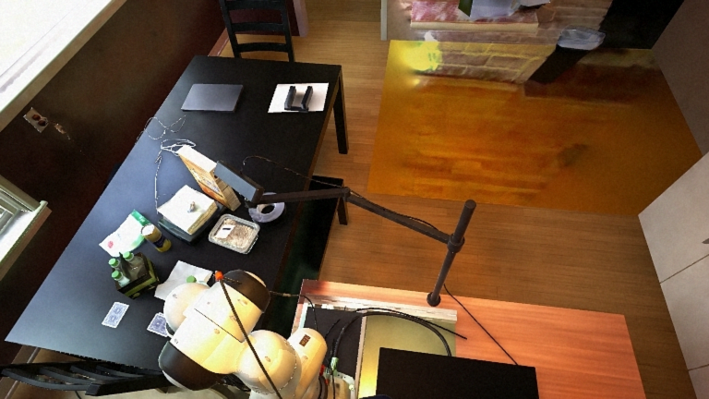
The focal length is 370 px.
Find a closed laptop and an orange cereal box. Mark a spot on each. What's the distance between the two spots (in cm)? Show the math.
Closed laptop: pixel (210, 101), depth ~ 204.4 cm
Orange cereal box: pixel (198, 169), depth ~ 147.3 cm
Offset in the image plane ~ 46.0 cm
Depth offset = 204.4 - 147.3 = 57.1 cm
Straight-line distance = sqrt(offset in the image plane**2 + depth offset**2) = sqrt(46.0**2 + 57.1**2) = 73.3 cm
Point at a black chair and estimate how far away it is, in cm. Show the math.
Position in the image: (283, 26)
Edge pixels: (227, 30), (290, 30)
Size in the image = 290 - 227 = 63 px
True size ~ 40.9 cm
Depth = focal length * true size / size in the image = 370 * 40.9 / 63 = 240.2 cm
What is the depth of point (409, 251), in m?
2.30
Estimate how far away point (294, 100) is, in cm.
203.1
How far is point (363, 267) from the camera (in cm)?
225.6
